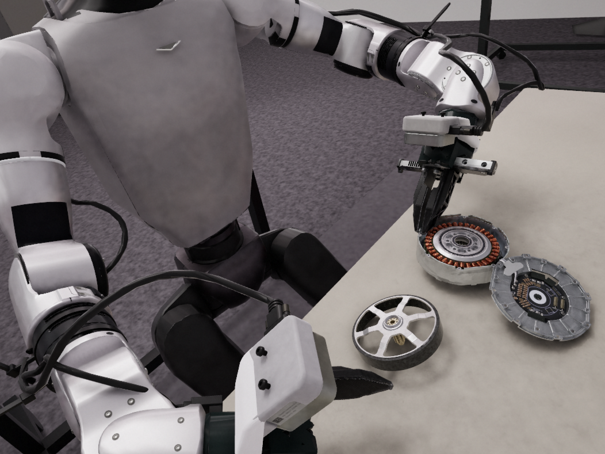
- Farther one, the silver spoked rotor located at x=390, y=329 or the motor housing located at x=450, y=247?
- It would be the motor housing.
- i need the depth for the point at x=104, y=325
In cm, please.
- Around 30.7cm.
- What's the distance to the point at x=510, y=374 from the camera position (cm)?
- I'd estimate 36.7cm.
- From the camera, how far is the point at x=413, y=273 (cm)?
- Looks like 48.7cm.
- Does the camera see the point at x=548, y=418 at a greater distance than the point at x=76, y=47? (yes/no)
- no
- Give the range difference of the point at x=156, y=345 relative to the point at x=523, y=375. In cm, please.
- 27.2cm.
